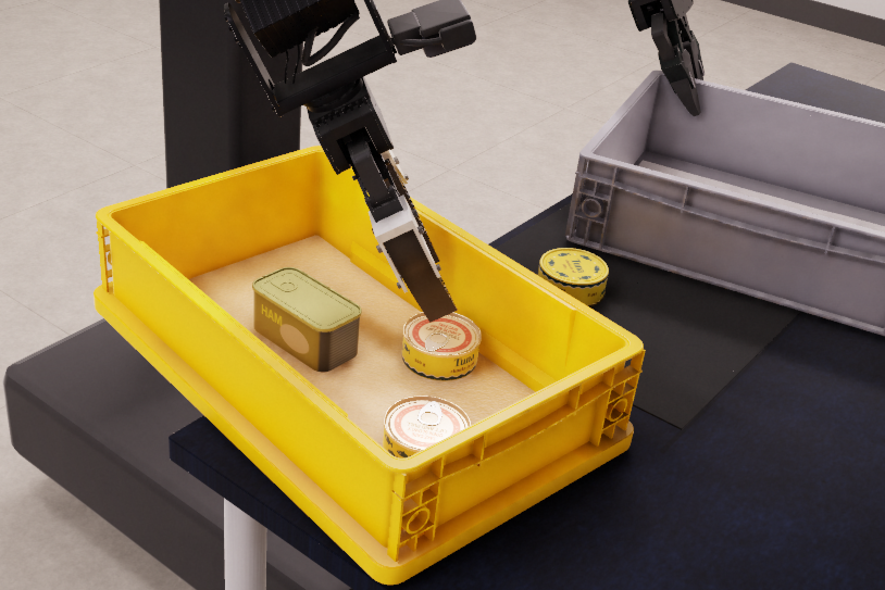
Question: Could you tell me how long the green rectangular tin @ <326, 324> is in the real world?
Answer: 118 mm

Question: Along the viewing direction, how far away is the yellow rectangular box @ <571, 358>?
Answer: 1004 mm

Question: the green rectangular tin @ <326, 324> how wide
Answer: 74 mm

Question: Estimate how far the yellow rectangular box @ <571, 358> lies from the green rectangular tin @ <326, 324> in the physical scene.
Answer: 221 mm

